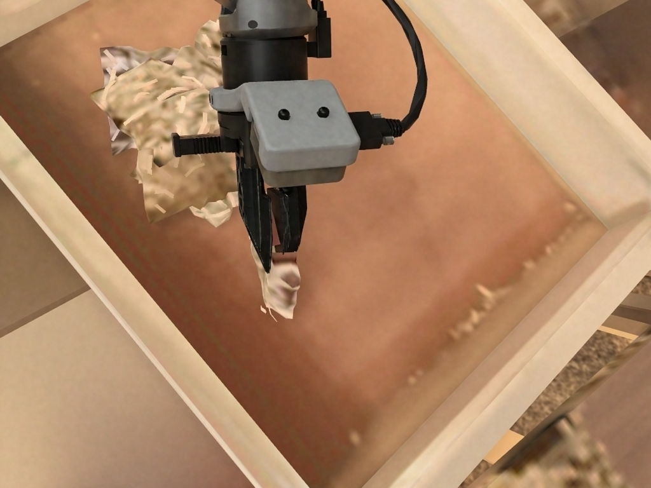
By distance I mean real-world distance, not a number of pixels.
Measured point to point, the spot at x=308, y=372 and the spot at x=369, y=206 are 13.1 cm apart.
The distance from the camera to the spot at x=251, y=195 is 36.7 cm.
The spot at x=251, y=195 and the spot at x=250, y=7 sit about 10.6 cm from each other.
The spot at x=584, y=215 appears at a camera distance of 50.7 cm.
